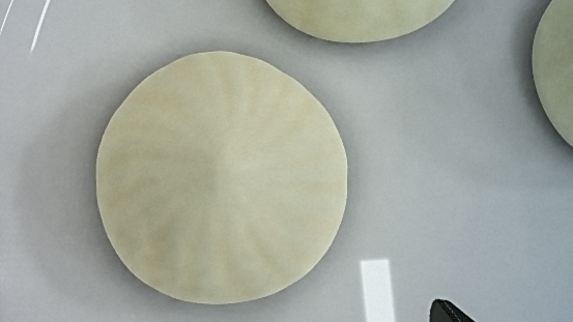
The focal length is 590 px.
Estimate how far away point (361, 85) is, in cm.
21.7
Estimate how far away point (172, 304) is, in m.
0.21
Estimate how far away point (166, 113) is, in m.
0.18
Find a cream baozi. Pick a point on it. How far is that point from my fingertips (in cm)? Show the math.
Where the fingertips would meet: at (208, 286), depth: about 12.3 cm
Cream baozi: at (210, 150), depth: about 16.5 cm
Ahead = object depth - fingertip depth = 16.5 - 12.3 = 4.2 cm
Right of the fingertips: about 0.0 cm
Down from the fingertips: about -2.8 cm
Distance = sqrt(ahead^2 + right^2 + down^2) = sqrt(4.2^2 + 0.0^2 + (-2.8)^2) = 5.0 cm
